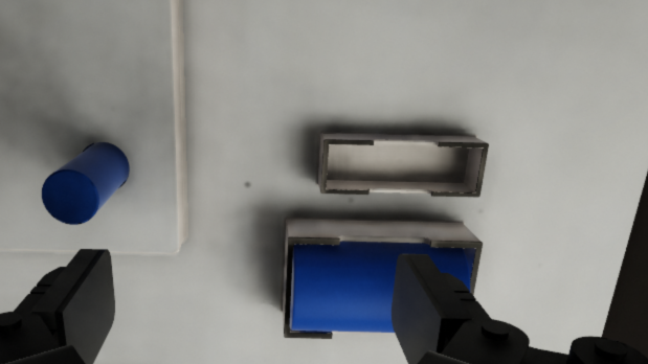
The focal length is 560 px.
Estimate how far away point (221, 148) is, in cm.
20.0
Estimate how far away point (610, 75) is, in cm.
18.9
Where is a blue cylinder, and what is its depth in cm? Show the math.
Position in the image: (74, 182)
Edges: (67, 163), (105, 201)
Span in the image = sqrt((105 - 67)^2 + (201 - 163)^2) = 54 px
Actual span: about 1.5 cm
Depth = focal length * actual span / span in the image = 560 * 1.5 / 54 = 15.6 cm
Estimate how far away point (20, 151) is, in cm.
18.7
